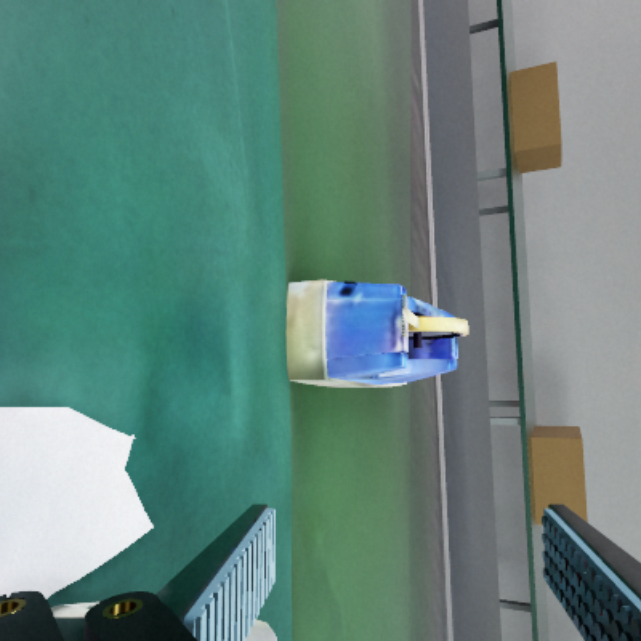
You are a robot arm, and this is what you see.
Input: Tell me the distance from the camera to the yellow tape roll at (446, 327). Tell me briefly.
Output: About 388 millimetres.
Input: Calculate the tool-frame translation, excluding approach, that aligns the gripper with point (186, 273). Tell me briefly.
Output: Go 118 millimetres left and 101 millimetres up.
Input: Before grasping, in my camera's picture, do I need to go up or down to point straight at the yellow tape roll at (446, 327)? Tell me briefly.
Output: Move up in the image.
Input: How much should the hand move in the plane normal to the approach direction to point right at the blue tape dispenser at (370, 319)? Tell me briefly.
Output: Move the gripper 19 millimetres left and 79 millimetres up.
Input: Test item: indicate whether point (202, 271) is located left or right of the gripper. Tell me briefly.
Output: My answer: left.
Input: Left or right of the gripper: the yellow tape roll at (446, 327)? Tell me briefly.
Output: That's right.
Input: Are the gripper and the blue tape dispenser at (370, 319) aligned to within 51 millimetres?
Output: No.
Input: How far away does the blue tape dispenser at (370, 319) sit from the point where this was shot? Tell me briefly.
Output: Roughly 336 millimetres from the viewpoint.
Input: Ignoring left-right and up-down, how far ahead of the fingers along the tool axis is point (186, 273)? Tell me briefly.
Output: 96 millimetres ahead.
